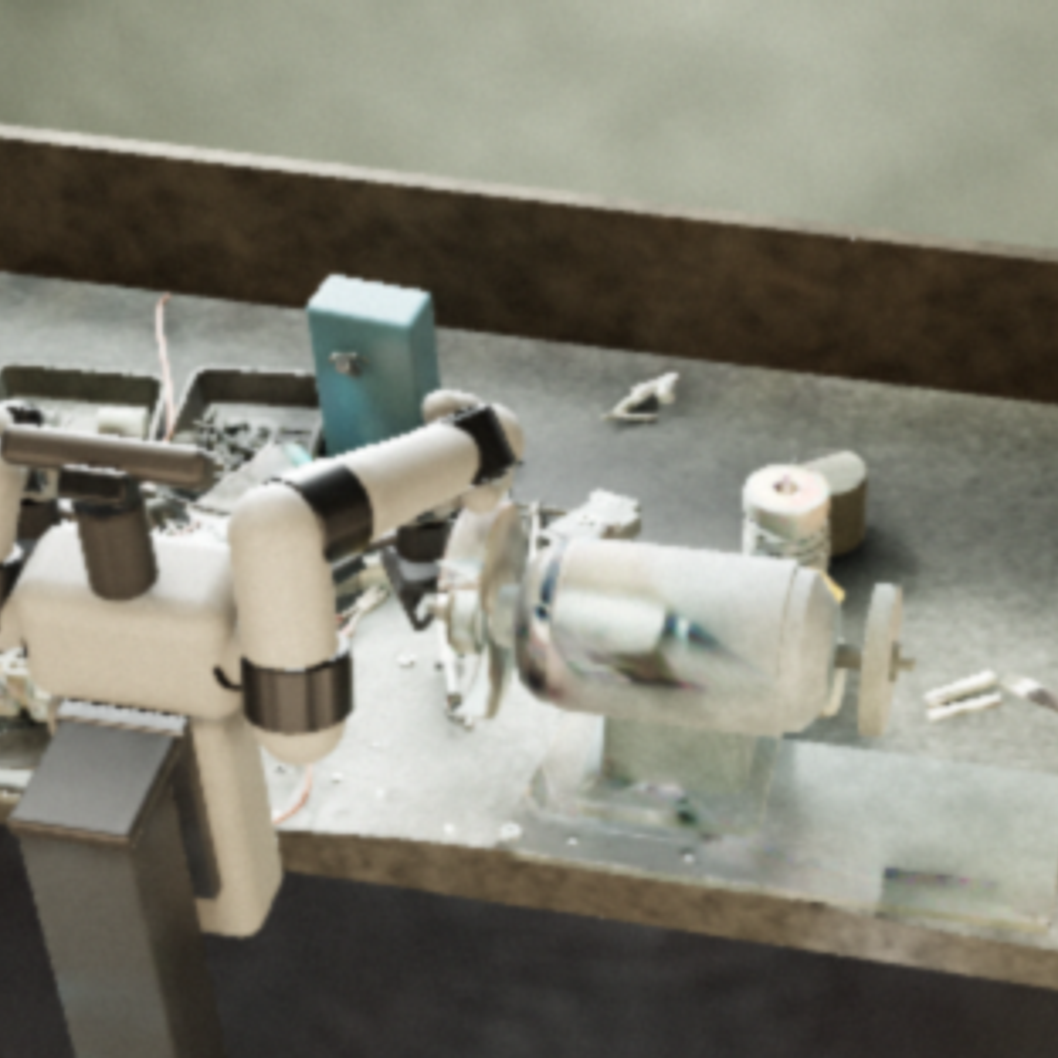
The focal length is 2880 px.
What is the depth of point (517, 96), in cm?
474.8
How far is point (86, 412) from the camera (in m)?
3.470
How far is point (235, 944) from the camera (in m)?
3.614
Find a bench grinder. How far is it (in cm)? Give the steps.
Location: (649, 652)
Edges: (726, 887), (773, 559)
Apparent span = √((773 − 726)² + (887 − 559)²) = 331 px
True span ≈ 33.3 cm
Depth = focal length × true span / apparent span = 2880 × 33.3 / 331 = 289.7 cm
